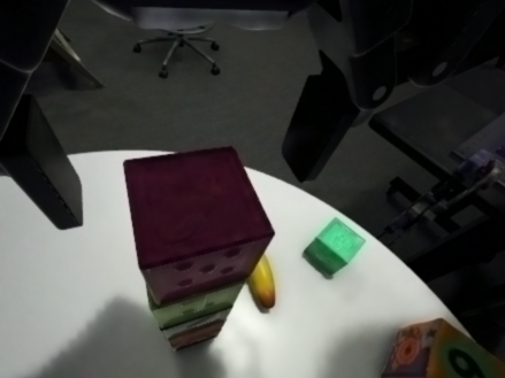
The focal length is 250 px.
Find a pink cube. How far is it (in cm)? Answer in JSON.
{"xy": [180, 194], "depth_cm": 10.9}
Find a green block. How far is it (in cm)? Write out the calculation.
Location: (334, 241)
Edges: (318, 265), (351, 228)
Apparent size = √((351 - 318)² + (265 - 228)²) = 50 px
Physical size ≈ 7.3 cm
Distance from the camera = focal length · physical size / apparent size = 250 · 7.3 / 50 = 36.5 cm
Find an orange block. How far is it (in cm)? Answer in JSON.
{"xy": [445, 355], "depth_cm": 26.6}
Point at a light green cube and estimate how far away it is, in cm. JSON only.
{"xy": [178, 311], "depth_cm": 16.1}
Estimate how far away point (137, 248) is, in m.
0.091
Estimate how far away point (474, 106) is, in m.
0.583
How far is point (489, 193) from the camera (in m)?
0.417
